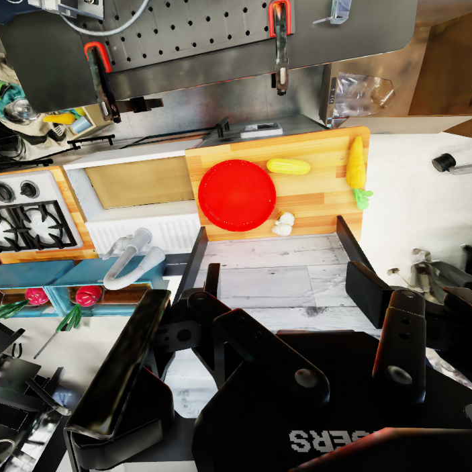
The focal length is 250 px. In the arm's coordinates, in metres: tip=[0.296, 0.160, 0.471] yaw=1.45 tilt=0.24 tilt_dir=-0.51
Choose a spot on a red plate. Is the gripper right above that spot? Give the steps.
Red plate: at (228, 198)
Spot straight below the gripper: (264, 146)
Error right in the image: about -0.081 m
Error up in the image: about -0.122 m
Image right, in the arm's axes = (cos(yaw), sin(yaw)) = (cos(1.45), sin(1.45)) = (0.121, 0.993)
Image up, in the arm's axes = (-sin(yaw), cos(yaw)) = (-0.993, 0.121)
Move = error right * image right + error up * image up = -0.081 * (0.121, 0.993) + (-0.122) * (-0.993, 0.121) = (0.111, -0.095) m
Goal = tip + move = (0.296, 0.160) + (0.111, -0.095) = (0.407, 0.065) m
Length of the move = sqrt(0.111^2 + (-0.095)^2) = 0.146 m
Lined up (within 0.02 m)? 0.146 >= 0.02, so no
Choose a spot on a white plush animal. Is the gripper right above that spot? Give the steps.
White plush animal: at (286, 227)
Spot straight below the gripper: (264, 146)
Error right in the image: about 0.057 m
Error up in the image: about -0.182 m
Image right, in the arm's axes = (cos(yaw), sin(yaw)) = (cos(1.45), sin(1.45)) = (0.121, 0.993)
Image up, in the arm's axes = (-sin(yaw), cos(yaw)) = (-0.993, 0.121)
Move = error right * image right + error up * image up = 0.057 * (0.121, 0.993) + (-0.182) * (-0.993, 0.121) = (0.188, 0.035) m
Goal = tip + move = (0.296, 0.160) + (0.188, 0.035) = (0.484, 0.195) m
Length of the move = sqrt(0.188^2 + 0.035^2) = 0.191 m
Lined up (within 0.02 m)? 0.191 >= 0.02, so no
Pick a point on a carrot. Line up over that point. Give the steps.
Carrot: at (356, 157)
Spot straight below the gripper: (264, 146)
Error right in the image: about 0.186 m
Error up in the image: about -0.017 m
Image right, in the arm's axes = (cos(yaw), sin(yaw)) = (cos(1.45), sin(1.45)) = (0.121, 0.993)
Image up, in the arm's axes = (-sin(yaw), cos(yaw)) = (-0.993, 0.121)
Move = error right * image right + error up * image up = 0.186 * (0.121, 0.993) + (-0.017) * (-0.993, 0.121) = (0.039, 0.183) m
Goal = tip + move = (0.296, 0.160) + (0.039, 0.183) = (0.335, 0.343) m
Length of the move = sqrt(0.039^2 + 0.183^2) = 0.187 m
Lined up before the move (within 0.02 m)? 0.187 >= 0.02, so no
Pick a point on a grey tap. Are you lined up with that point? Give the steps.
Grey tap: at (113, 285)
Spot straight below the gripper: (264, 146)
Error right in the image: about -0.283 m
Error up in the image: about -0.218 m
Image right, in the arm's axes = (cos(yaw), sin(yaw)) = (cos(1.45), sin(1.45)) = (0.121, 0.993)
Image up, in the arm's axes = (-sin(yaw), cos(yaw)) = (-0.993, 0.121)
Move = error right * image right + error up * image up = -0.283 * (0.121, 0.993) + (-0.218) * (-0.993, 0.121) = (0.182, -0.307) m
Goal = tip + move = (0.296, 0.160) + (0.182, -0.307) = (0.478, -0.147) m
Length of the move = sqrt(0.182^2 + (-0.307)^2) = 0.357 m
Lined up (within 0.02 m)? 0.357 >= 0.02, so no
